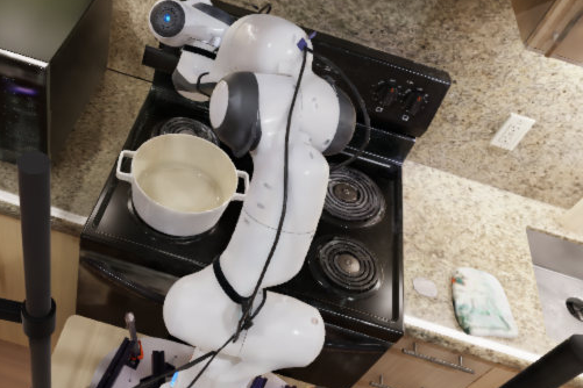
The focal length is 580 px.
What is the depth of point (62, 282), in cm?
159.8
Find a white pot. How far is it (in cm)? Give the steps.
Location: (179, 199)
Opposite edges: (148, 140), (216, 222)
Size in the image = sqrt((216 - 148)^2 + (222 - 140)^2) = 107 px
Real size: about 25.3 cm
Depth = focal length * real size / size in the image = 580 * 25.3 / 107 = 137.1 cm
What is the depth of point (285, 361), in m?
0.882
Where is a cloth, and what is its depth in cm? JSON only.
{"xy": [480, 317], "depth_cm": 141.3}
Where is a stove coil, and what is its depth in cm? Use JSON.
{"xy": [342, 189], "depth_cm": 154.6}
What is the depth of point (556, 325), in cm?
169.1
